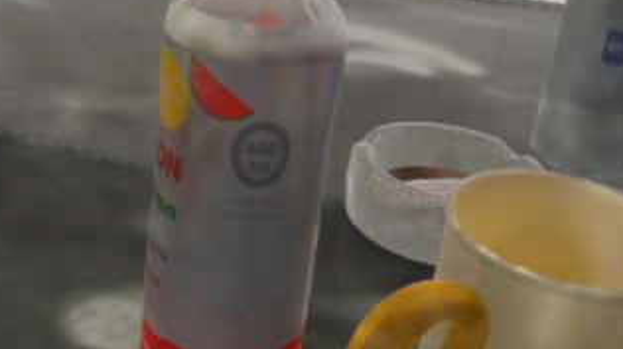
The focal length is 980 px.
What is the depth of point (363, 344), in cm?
30.9
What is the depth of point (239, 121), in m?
0.303
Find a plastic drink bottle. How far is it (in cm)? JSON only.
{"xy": [207, 209], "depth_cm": 31.7}
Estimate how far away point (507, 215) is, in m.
0.398
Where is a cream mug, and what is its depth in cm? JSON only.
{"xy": [513, 348], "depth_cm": 32.9}
